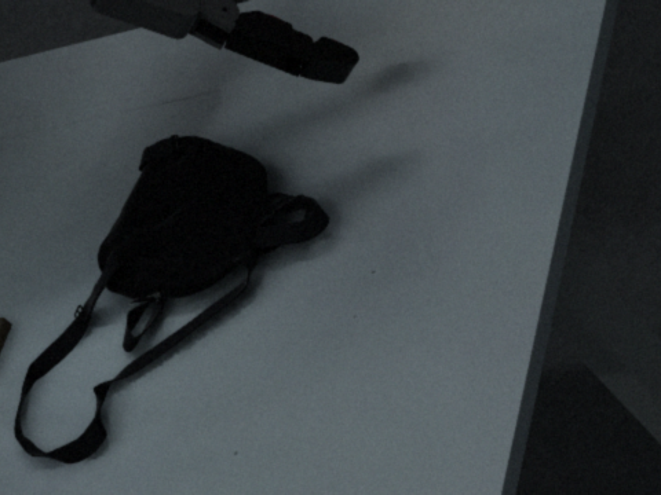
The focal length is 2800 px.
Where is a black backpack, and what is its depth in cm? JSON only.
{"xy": [187, 235], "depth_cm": 322.6}
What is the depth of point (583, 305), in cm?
316.7
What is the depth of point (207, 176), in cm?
326.8
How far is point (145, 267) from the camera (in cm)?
324.3
